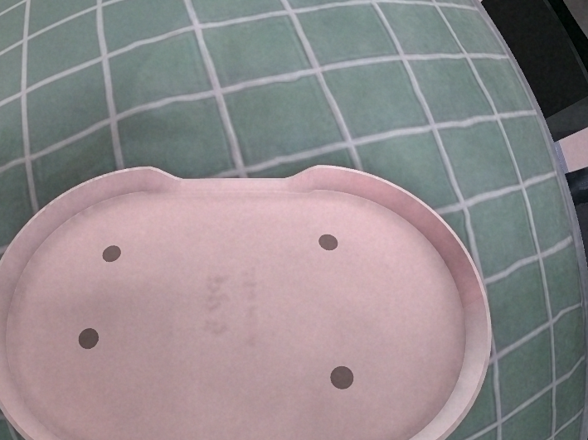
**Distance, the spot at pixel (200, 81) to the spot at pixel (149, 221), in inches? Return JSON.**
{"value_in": 2.7}

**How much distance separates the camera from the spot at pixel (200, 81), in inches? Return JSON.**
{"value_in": 5.6}

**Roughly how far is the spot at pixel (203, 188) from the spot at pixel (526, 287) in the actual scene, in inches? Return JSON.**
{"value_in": 6.6}

